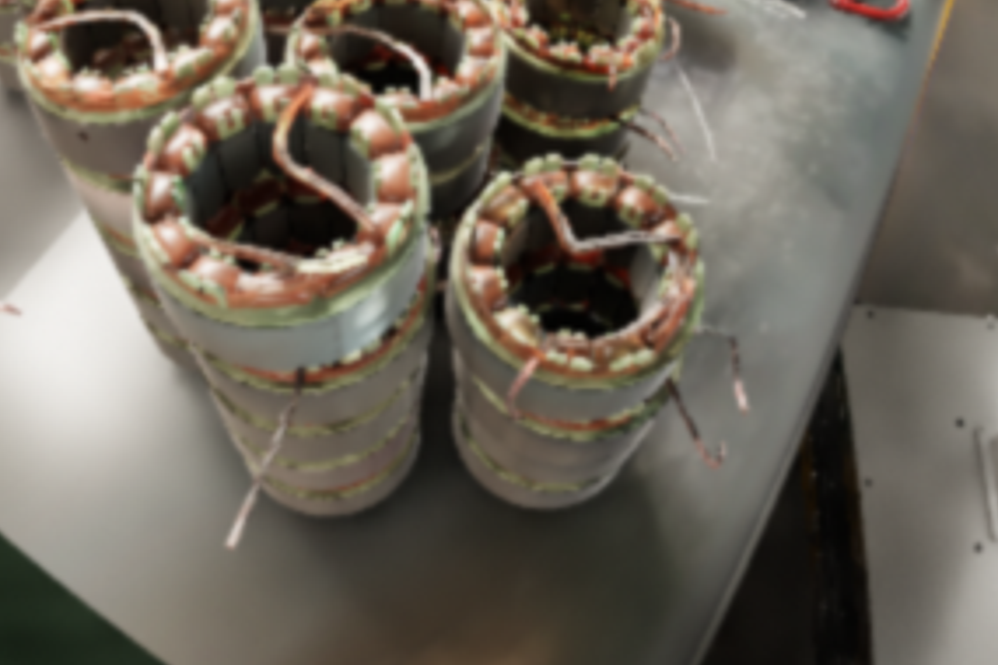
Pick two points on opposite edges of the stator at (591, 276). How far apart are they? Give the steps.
Physical size ≈ 12.6 cm
Opposite edges: (586, 157), (598, 419)
Size in the image = √((598 - 586)² + (419 - 157)²) = 262 px
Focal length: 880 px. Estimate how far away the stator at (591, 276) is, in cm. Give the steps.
Distance from the camera = focal length × physical size / size in the image = 880 × 12.6 / 262 = 42.3 cm
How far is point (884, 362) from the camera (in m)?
1.172
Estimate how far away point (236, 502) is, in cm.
55.7
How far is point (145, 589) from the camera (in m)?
0.524
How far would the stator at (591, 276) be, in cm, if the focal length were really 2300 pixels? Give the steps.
Distance from the camera = focal length × physical size / size in the image = 2300 × 12.6 / 262 = 110.6 cm
